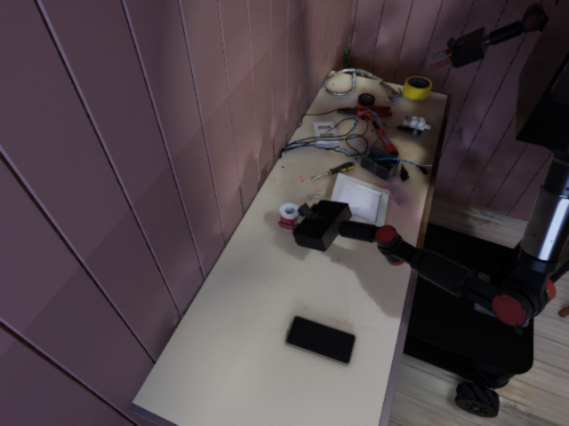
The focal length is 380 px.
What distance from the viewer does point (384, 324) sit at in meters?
0.91

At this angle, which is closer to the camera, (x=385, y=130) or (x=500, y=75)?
(x=385, y=130)

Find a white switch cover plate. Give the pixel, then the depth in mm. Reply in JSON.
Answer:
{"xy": [315, 129], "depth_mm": 1365}

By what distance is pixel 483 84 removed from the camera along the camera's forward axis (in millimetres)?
1685

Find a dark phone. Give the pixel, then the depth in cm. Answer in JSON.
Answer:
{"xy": [333, 345], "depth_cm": 86.6}

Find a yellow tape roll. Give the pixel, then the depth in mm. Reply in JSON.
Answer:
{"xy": [420, 89], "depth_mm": 1460}

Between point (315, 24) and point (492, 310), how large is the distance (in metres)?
0.98

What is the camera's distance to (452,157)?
200.5 cm

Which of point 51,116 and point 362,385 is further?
point 362,385

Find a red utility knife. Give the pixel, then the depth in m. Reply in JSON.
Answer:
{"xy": [385, 138], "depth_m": 1.323}

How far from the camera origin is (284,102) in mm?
1162

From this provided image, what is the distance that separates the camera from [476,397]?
1.44 metres

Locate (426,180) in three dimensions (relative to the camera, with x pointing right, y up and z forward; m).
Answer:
(0.452, 0.103, 1.218)

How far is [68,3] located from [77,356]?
485mm

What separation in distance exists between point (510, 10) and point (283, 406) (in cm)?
159.7

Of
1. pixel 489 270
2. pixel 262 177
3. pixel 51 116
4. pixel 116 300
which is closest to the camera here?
pixel 51 116

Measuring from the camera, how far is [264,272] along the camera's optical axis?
997 mm

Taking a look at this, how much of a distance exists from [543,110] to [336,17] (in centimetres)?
92.1

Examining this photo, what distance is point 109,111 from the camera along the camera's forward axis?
500mm

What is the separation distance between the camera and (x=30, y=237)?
44.2 cm

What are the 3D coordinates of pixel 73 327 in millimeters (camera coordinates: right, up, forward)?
(-308, -168, 557)
